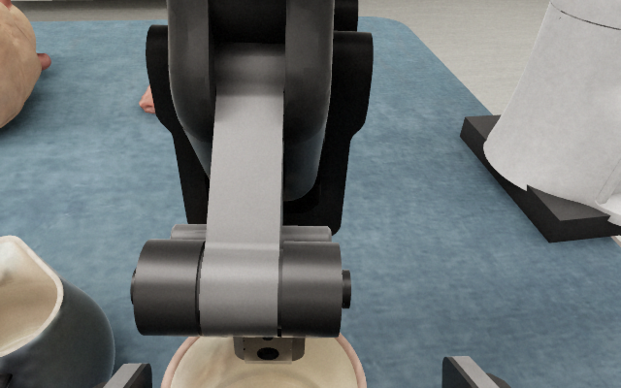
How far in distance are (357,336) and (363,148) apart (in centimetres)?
23.0

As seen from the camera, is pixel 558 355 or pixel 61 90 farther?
pixel 61 90

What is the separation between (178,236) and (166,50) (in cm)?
3.3

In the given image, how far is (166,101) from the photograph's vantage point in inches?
3.38

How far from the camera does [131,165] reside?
449 mm

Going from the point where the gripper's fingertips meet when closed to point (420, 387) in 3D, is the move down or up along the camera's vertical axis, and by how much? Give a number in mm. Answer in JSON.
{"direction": "down", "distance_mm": 57}

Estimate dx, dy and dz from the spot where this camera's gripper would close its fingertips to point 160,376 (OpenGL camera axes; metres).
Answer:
(-0.085, -0.050, -0.135)

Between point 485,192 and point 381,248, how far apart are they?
132 millimetres

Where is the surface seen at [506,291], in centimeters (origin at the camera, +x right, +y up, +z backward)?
(14.2, -7.1, -34.5)

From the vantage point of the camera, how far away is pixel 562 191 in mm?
396

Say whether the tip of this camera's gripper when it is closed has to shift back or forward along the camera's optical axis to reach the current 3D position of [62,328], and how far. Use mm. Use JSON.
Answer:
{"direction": "forward", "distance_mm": 85}

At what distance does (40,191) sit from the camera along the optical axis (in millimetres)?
412

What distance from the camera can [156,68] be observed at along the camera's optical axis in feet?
0.268

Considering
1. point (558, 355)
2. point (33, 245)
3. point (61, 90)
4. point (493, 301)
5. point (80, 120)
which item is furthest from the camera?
point (61, 90)

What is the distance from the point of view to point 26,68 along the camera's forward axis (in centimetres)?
48.9

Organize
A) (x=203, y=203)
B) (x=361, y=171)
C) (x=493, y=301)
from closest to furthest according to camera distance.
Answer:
(x=203, y=203) → (x=493, y=301) → (x=361, y=171)

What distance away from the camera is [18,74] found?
1.501 feet

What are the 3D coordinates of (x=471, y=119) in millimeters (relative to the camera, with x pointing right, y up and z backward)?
(169, 78, -501)

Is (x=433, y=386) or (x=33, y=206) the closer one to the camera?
(x=433, y=386)

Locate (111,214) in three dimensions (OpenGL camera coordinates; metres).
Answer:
(-0.165, -0.017, -0.392)

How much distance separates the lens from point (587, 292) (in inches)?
13.71

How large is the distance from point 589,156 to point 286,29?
0.389 metres

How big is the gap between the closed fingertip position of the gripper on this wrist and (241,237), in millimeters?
102

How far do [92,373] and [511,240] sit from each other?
0.318 metres

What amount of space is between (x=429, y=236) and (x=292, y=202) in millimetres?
302

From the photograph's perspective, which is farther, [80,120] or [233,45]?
[80,120]

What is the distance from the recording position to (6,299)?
278mm
